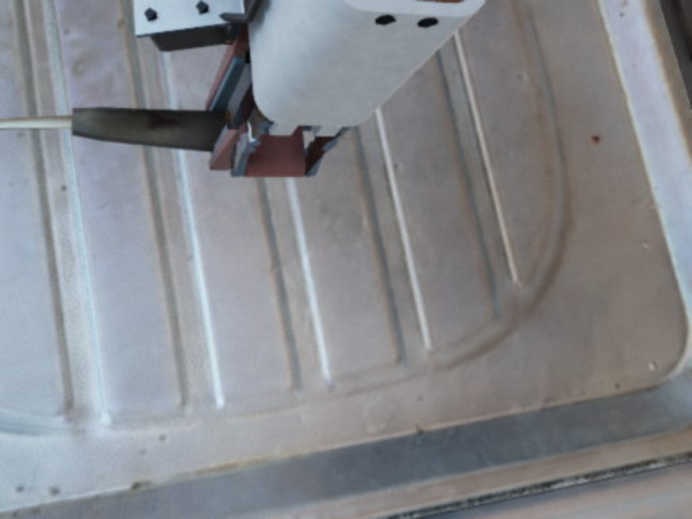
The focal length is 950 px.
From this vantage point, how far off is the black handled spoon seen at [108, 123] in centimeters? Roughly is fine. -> 39
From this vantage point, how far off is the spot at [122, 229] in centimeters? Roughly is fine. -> 47
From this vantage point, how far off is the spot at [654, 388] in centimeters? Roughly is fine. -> 49
